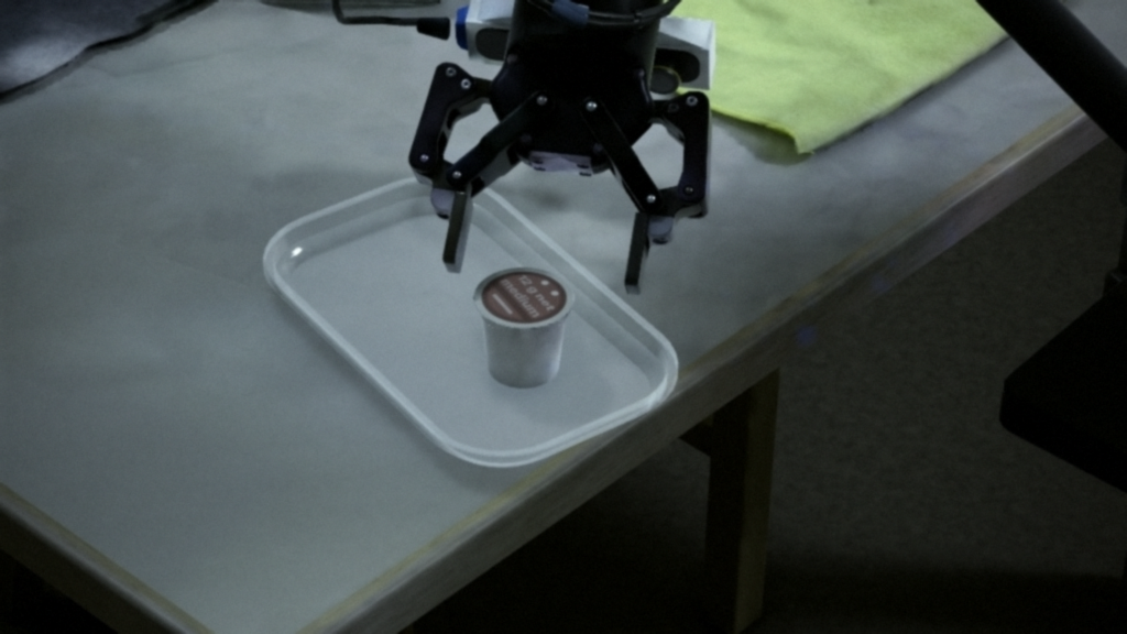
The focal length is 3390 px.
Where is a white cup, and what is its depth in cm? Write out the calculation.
Location: (516, 298)
Endpoints: (518, 267), (541, 385)
Apparent size = sqrt((541 - 518)**2 + (385 - 267)**2) = 120 px
True size ~ 6.1 cm
Distance from the camera = focal length * true size / apparent size = 3390 * 6.1 / 120 = 172.3 cm
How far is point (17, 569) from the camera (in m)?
2.620
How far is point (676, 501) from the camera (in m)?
2.804
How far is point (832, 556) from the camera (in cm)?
275.4
